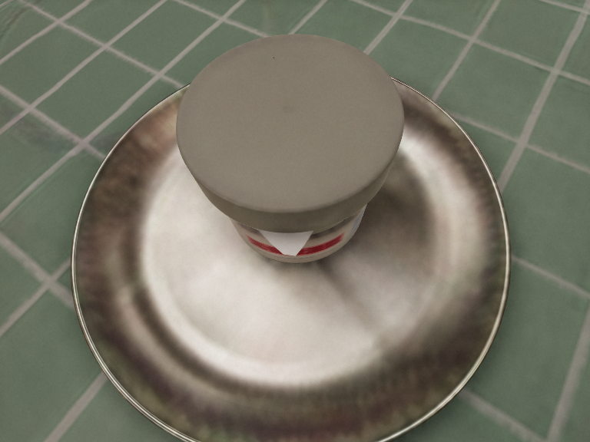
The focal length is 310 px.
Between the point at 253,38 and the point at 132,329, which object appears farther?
the point at 253,38

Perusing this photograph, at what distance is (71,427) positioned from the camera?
9.1cm

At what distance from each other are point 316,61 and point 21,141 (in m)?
0.140

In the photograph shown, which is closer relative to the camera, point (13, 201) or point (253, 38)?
point (13, 201)

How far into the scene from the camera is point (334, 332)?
0.317ft

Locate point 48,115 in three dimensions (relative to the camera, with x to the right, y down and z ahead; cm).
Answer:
(-11.3, -4.9, 14.2)

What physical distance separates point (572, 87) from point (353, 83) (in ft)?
0.411

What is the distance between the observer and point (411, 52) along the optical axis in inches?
5.78

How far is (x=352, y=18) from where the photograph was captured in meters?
0.159

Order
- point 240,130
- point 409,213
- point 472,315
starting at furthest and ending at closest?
1. point 409,213
2. point 472,315
3. point 240,130

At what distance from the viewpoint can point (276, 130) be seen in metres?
0.069

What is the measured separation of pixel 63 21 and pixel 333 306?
20.8 cm

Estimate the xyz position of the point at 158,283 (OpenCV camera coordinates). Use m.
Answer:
(-0.047, 0.021, 0.106)

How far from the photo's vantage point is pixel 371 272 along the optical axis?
10.4cm

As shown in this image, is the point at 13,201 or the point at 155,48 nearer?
the point at 13,201

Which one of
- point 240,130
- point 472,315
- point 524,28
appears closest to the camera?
point 240,130

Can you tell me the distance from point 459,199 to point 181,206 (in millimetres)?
101

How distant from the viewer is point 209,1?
0.171 metres

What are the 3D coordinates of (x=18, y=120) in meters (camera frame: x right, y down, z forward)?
(-0.127, -0.046, 0.142)

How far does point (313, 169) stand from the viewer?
2.55 inches

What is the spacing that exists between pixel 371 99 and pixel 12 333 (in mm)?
133

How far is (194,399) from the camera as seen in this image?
8.6 centimetres

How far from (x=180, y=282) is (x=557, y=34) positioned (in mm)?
202
